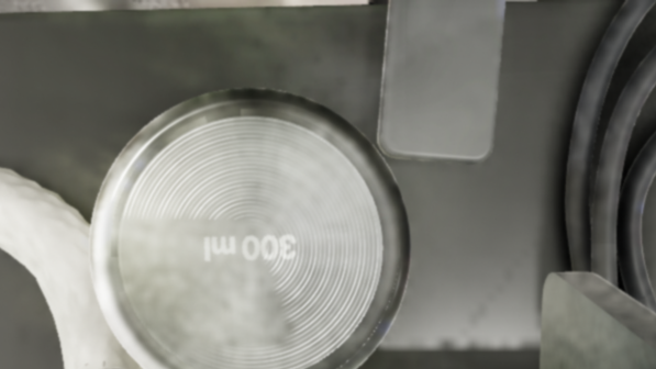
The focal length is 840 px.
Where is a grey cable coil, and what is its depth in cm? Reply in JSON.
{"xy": [610, 241], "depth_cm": 20.3}
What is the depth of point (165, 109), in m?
0.214
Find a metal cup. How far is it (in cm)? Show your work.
Location: (270, 278)
Endpoints: (89, 248), (410, 248)
Size in the image = 410 - 89 = 321 px
Real size ≈ 5.5 cm
Distance = focal length * real size / size in the image = 840 * 5.5 / 321 = 14.4 cm
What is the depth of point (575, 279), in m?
0.101
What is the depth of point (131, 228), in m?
0.145
